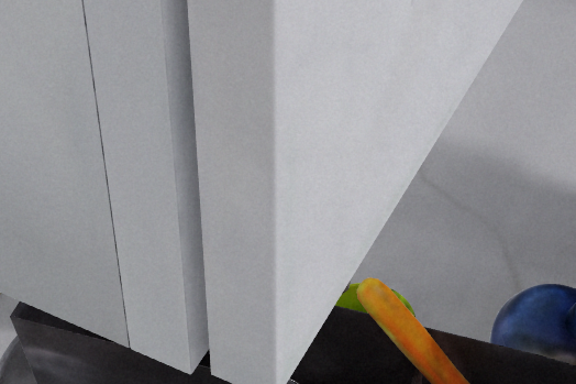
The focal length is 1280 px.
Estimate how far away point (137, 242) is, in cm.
30.8
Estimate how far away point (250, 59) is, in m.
0.25
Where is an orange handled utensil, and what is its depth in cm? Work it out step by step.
Position in the image: (442, 368)
Opposite edges: (426, 379), (449, 359)
Size in pixels = √((449 - 426)² + (379 - 359)²) = 30 px
Actual size ≈ 1.4 cm
Distance from the camera = focal length × actual size / size in pixels = 1280 × 1.4 / 30 = 59.7 cm
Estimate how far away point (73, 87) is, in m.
0.28
